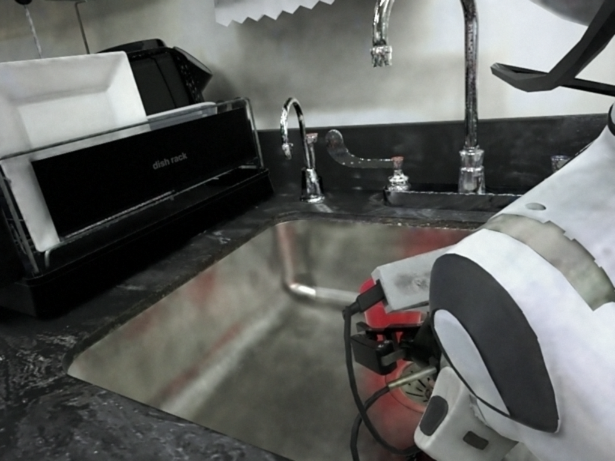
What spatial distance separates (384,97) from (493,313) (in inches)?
20.68

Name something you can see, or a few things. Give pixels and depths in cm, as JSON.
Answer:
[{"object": "faucet handle", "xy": [349, 159], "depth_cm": 66.0}, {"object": "faucet spout", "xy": [469, 38], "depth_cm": 53.4}, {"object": "dish rack", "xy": [152, 179], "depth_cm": 56.1}]

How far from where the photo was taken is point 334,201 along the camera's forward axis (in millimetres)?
712

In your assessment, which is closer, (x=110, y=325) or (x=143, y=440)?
(x=143, y=440)

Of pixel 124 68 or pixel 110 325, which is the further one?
pixel 124 68

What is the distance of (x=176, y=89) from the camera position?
677 millimetres

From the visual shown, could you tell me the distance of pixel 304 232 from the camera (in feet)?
2.287

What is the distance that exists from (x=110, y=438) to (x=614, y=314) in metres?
0.308

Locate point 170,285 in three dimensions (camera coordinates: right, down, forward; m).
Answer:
(-0.156, 0.062, 0.513)

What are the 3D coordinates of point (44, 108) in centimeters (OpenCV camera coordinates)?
(-27.5, -12.8, 47.3)

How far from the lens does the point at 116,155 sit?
0.517 meters

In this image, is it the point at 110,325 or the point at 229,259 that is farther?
the point at 229,259

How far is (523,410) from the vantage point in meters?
0.245

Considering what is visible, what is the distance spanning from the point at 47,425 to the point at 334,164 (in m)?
0.555

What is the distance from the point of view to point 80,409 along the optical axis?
330 mm

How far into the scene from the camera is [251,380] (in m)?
0.558

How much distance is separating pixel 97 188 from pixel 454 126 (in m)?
0.474

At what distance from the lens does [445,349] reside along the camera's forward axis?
28.4 cm
